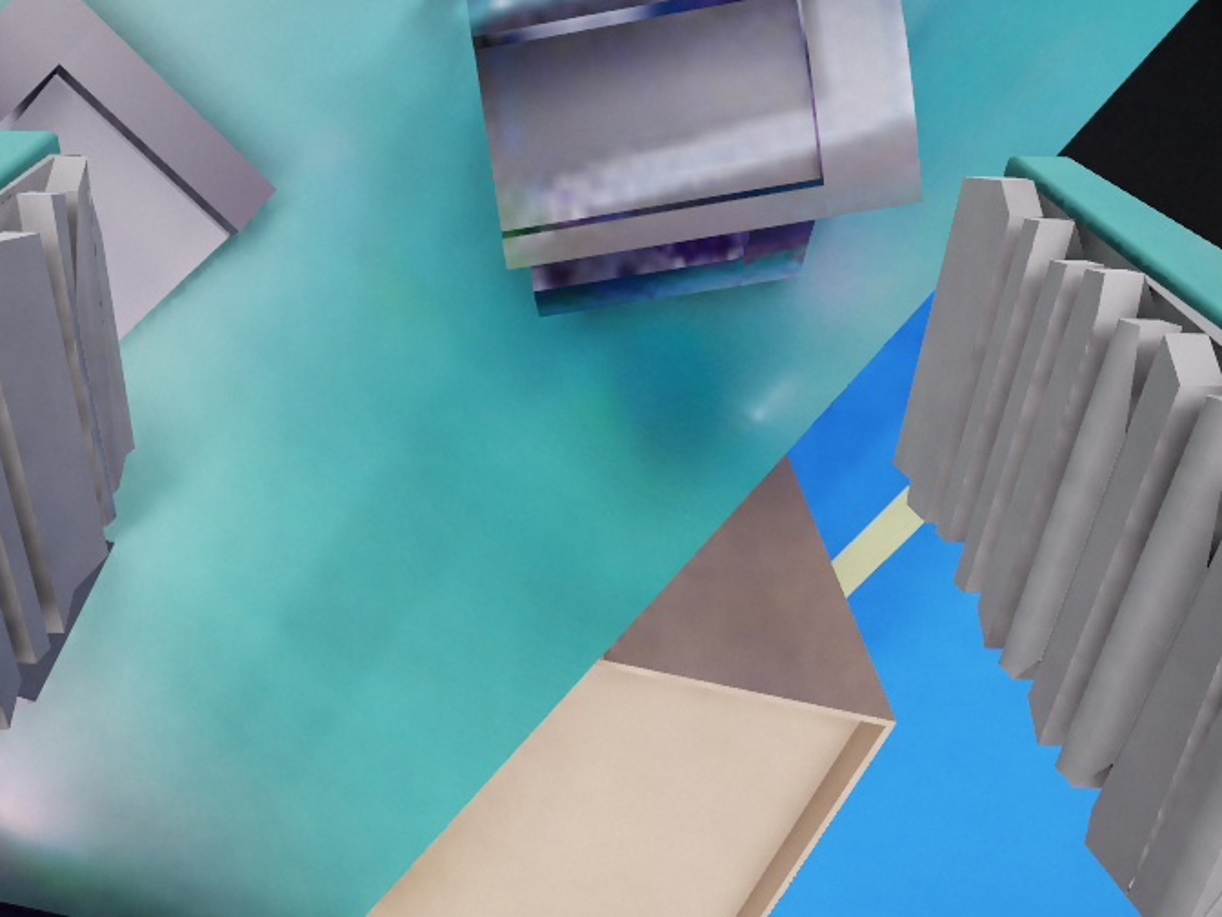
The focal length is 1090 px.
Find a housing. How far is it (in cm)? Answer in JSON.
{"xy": [768, 90], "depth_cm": 10.5}
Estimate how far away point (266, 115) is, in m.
0.16
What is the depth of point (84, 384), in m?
0.07
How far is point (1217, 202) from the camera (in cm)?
49.9
